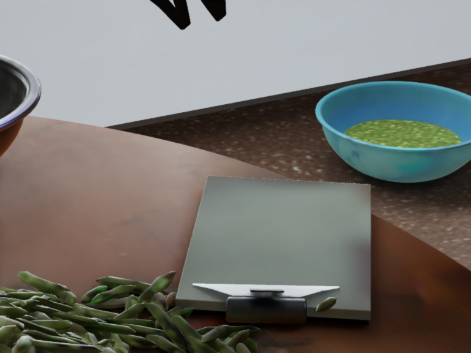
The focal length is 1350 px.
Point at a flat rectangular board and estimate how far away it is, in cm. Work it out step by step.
Location: (249, 254)
Edges: (188, 247), (370, 257)
Span in pixels = sqrt((370 - 188)**2 + (257 - 247)**2) = 182 px
Actual span ~ 14.2 cm
Depth = focal length * actual span / span in pixels = 1350 * 14.2 / 182 = 105.3 cm
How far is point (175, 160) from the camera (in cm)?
123.4
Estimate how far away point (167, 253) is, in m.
1.074
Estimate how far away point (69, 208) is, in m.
1.144
